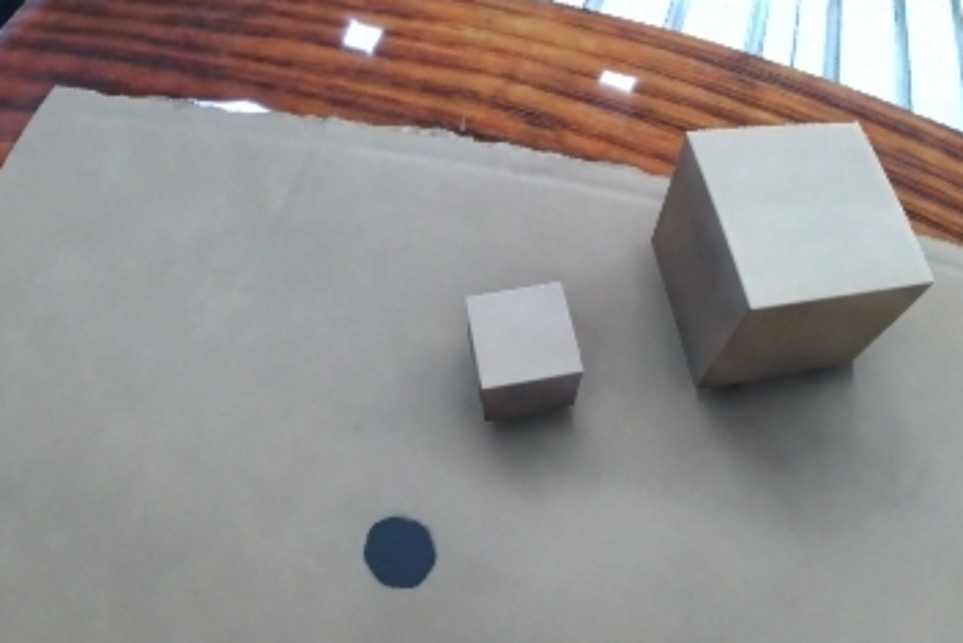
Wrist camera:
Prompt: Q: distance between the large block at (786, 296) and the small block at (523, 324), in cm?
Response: ~7 centimetres

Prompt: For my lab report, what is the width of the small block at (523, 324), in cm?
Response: ~3 centimetres

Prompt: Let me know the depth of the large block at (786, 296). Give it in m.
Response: ~0.17 metres

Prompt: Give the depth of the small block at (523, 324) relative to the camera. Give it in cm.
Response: ~20 centimetres

